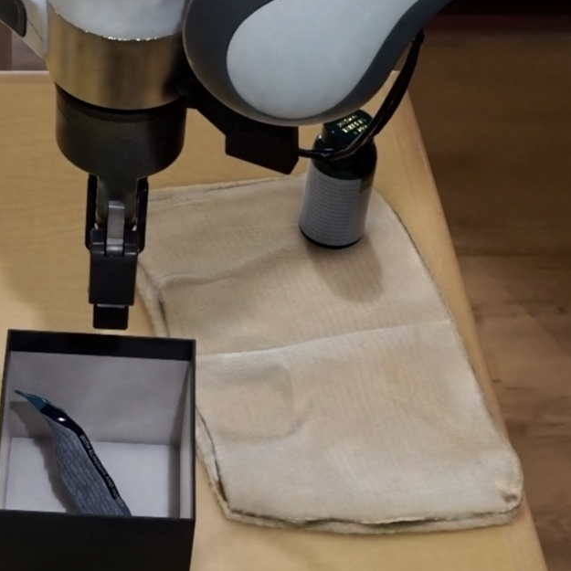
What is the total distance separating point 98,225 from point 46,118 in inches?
17.79

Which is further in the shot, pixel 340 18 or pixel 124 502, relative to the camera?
pixel 124 502

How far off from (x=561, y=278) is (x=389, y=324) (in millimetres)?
1274

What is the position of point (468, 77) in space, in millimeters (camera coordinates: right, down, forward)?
(282, -321, 2935)

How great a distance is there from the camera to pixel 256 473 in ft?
4.124

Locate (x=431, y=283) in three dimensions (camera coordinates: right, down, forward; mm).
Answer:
(110, -1, 1423)

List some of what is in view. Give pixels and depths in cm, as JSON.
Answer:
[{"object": "snack bar", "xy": [68, 440], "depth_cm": 117.8}, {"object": "bottle", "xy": [329, 193], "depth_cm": 140.0}]

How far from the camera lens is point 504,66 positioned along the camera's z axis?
2967 millimetres

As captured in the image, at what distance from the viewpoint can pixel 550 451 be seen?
93.66 inches

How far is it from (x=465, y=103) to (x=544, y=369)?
0.561 m

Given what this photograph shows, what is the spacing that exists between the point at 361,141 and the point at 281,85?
9.60 inches

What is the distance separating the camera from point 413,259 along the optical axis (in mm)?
1440

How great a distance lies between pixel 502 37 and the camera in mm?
3023

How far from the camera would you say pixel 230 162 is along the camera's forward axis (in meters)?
1.510

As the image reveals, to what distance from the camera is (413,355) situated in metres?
1.364

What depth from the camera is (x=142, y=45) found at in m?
0.987
